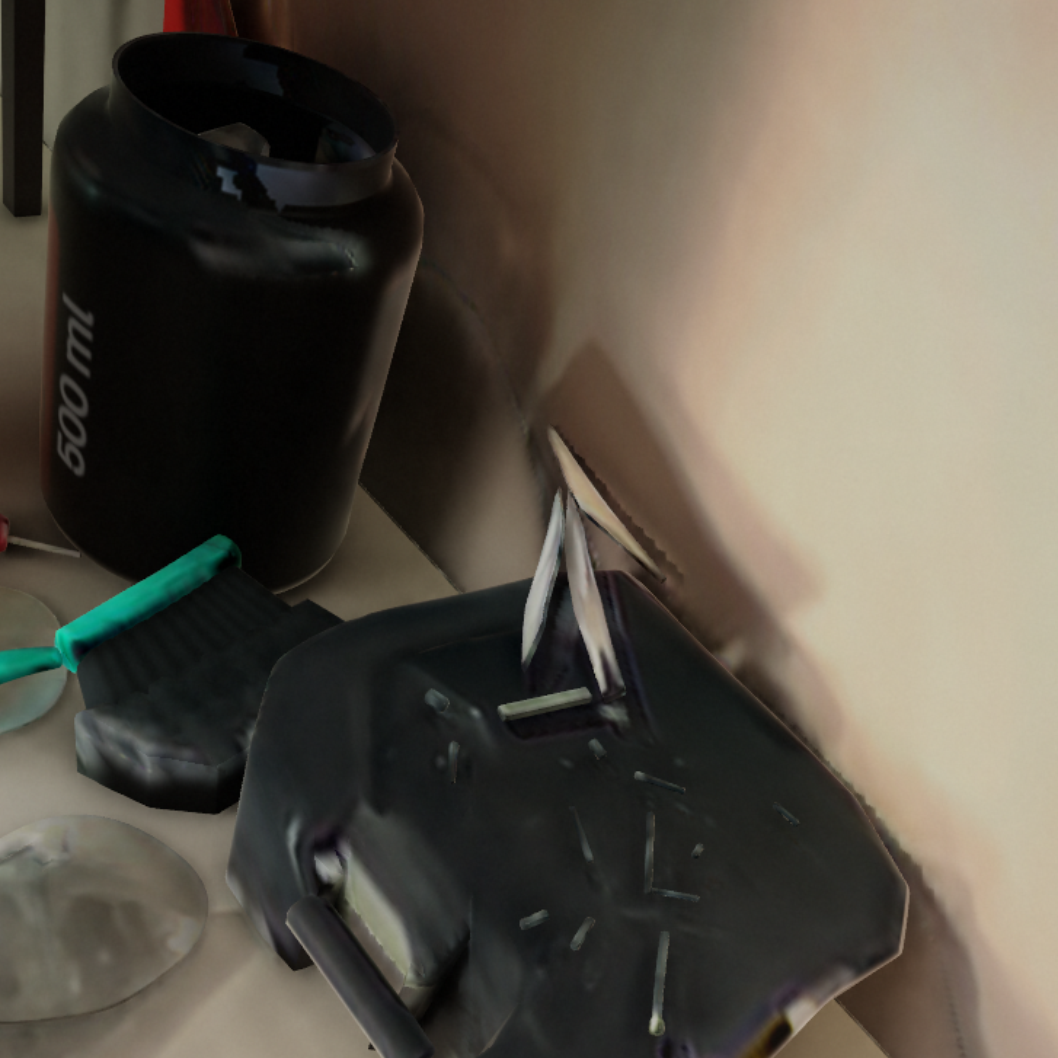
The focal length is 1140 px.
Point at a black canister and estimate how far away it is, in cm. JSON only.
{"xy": [170, 262], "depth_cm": 43.3}
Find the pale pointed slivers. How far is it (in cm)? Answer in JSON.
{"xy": [597, 652], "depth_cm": 44.2}
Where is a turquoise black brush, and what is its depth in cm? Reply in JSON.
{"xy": [168, 652], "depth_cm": 48.1}
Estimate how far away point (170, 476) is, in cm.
50.2
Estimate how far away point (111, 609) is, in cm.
47.4
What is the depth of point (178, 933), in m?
0.44
